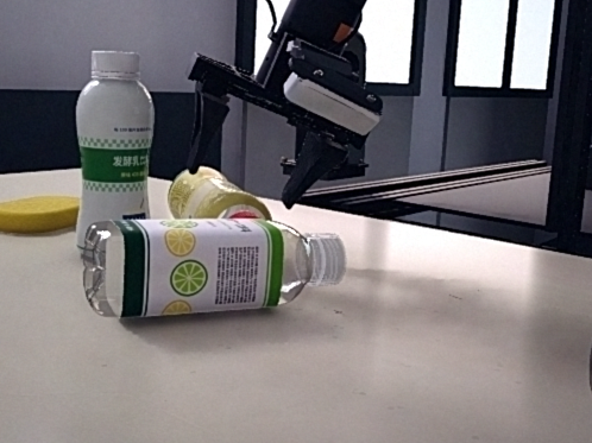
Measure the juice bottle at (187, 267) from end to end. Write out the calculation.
Physical size ≈ 16.5 cm
Endpoints: (84, 269), (325, 266)
Size in pixels = √((325 − 84)² + (269 − 266)²) = 241 px
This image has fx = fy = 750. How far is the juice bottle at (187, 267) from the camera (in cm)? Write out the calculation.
Distance = focal length × physical size / size in pixels = 750 × 16.5 / 241 = 51.3 cm
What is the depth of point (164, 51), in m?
1.96
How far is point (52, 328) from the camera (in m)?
0.46
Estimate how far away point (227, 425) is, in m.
0.35
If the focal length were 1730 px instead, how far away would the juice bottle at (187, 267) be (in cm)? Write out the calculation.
Distance = focal length × physical size / size in pixels = 1730 × 16.5 / 241 = 118.4 cm
